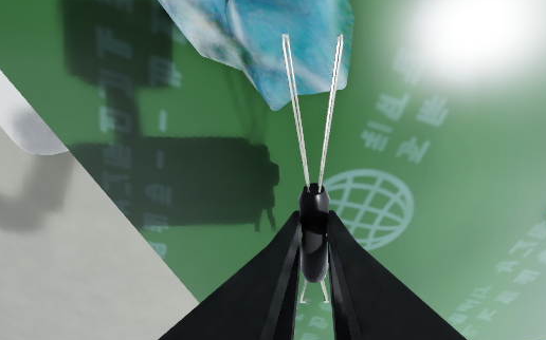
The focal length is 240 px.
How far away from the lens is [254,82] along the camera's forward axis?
13.4cm

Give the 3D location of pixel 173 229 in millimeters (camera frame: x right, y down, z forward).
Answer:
(-71, 43, 207)

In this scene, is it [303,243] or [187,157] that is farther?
[187,157]

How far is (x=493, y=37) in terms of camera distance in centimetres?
9.9

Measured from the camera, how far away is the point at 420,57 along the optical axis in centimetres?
11.2

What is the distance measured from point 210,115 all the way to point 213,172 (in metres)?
0.04

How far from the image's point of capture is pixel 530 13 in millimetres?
90

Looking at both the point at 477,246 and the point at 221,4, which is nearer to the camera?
the point at 221,4

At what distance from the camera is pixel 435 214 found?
161 mm

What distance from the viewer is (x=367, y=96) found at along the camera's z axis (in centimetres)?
12.8

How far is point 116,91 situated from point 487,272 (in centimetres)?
31.2

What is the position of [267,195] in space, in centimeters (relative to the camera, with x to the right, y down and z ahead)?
(0.0, 1.7, 17.7)

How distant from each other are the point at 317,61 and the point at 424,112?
7.5 cm

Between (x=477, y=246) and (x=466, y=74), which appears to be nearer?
(x=466, y=74)

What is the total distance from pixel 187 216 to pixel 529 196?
10.05 inches

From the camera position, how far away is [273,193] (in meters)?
0.17

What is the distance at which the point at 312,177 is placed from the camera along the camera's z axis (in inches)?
6.42
